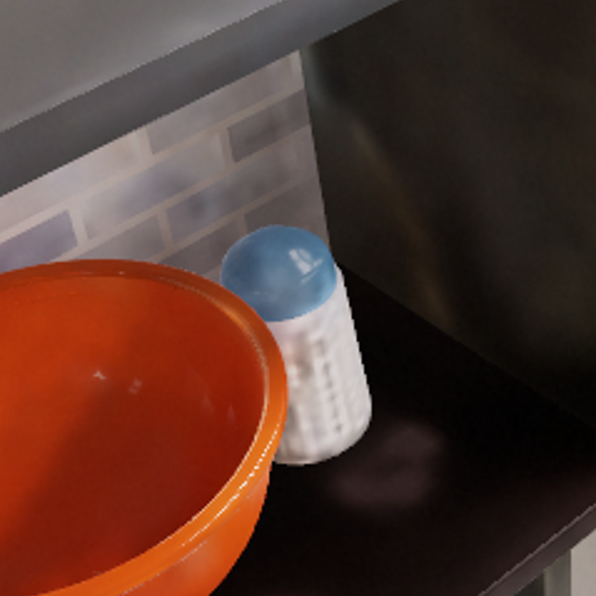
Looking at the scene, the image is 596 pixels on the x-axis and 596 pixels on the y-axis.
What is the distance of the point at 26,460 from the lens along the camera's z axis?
0.361 m

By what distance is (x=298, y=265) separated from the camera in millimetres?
337

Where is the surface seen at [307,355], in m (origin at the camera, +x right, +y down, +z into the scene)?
(0.002, 0.014, 0.344)

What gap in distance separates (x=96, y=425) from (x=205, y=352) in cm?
3.7

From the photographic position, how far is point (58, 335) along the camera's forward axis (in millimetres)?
361

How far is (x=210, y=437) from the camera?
34.9 cm

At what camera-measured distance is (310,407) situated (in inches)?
13.90

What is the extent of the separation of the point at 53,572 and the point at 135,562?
0.245 feet

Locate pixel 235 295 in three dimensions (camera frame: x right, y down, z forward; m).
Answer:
(-0.014, -0.001, 0.335)

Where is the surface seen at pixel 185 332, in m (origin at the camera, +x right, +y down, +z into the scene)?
(-0.027, 0.008, 0.350)

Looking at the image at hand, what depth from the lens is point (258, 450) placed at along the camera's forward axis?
0.965 feet

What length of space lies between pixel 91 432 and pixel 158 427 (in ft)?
0.058

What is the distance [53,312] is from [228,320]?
0.050 metres

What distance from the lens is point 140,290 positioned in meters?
0.351

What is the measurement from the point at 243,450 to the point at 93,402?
0.157 ft

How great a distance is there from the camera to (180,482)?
351 millimetres

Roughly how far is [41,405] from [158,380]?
30 millimetres

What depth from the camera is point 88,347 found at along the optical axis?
362 mm
